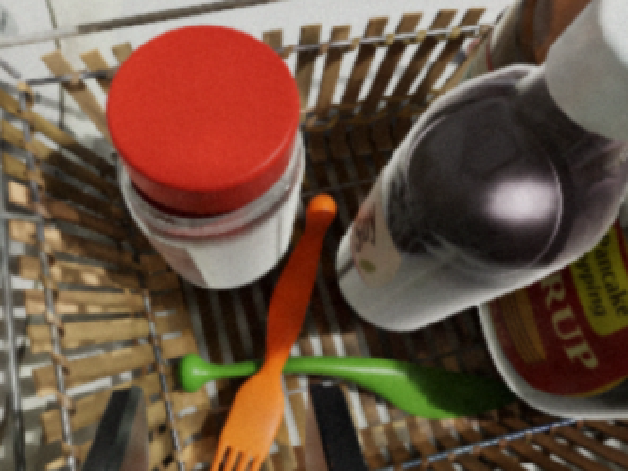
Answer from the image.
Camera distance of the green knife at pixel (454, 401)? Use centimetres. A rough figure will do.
26 centimetres.
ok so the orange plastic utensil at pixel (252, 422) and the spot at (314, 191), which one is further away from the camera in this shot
The spot at (314, 191).
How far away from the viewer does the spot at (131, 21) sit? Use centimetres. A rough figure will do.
20 centimetres.
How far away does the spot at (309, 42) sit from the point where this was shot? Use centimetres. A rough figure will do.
23 centimetres.
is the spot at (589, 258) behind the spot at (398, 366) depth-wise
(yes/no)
No.
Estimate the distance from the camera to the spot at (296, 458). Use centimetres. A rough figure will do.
24 centimetres.
